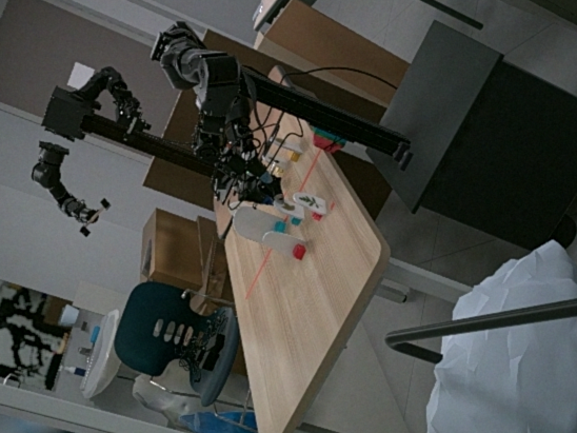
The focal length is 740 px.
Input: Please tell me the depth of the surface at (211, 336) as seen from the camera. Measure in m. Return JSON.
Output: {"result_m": 3.43}
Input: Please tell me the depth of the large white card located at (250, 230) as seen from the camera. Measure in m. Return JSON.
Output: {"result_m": 2.18}
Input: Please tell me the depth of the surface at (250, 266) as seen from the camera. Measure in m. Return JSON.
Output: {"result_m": 2.39}
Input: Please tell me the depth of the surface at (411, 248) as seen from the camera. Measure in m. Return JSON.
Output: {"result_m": 3.05}
